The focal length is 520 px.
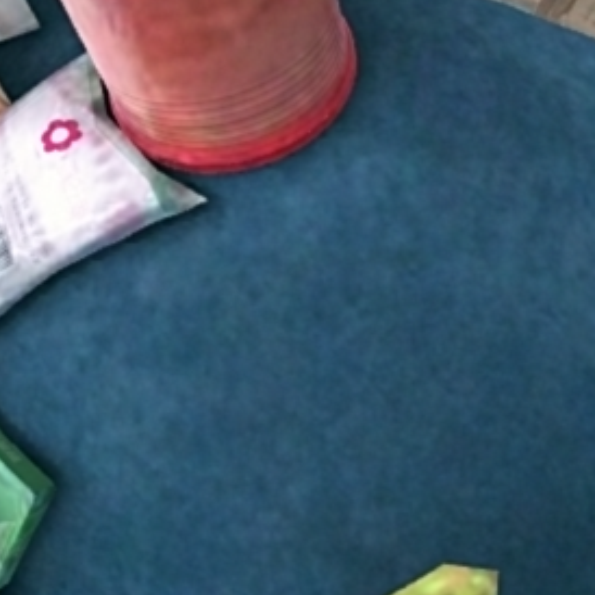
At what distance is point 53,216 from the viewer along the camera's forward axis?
21.3 cm

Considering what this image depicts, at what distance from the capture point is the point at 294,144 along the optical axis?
0.754 feet

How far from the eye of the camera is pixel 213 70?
170 millimetres

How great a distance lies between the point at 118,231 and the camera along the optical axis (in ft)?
0.71

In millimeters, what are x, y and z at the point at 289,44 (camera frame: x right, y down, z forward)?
(-4, -93, 175)

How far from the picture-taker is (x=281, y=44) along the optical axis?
0.564 ft

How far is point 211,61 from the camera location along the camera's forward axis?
166mm

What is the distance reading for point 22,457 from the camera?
0.22 m

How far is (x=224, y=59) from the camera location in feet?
0.55

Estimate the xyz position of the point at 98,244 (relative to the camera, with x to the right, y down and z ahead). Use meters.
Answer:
(-0.087, -0.027, 0.220)

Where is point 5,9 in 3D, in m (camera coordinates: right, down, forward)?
(-0.165, -0.181, 0.242)

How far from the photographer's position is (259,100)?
7.65 inches
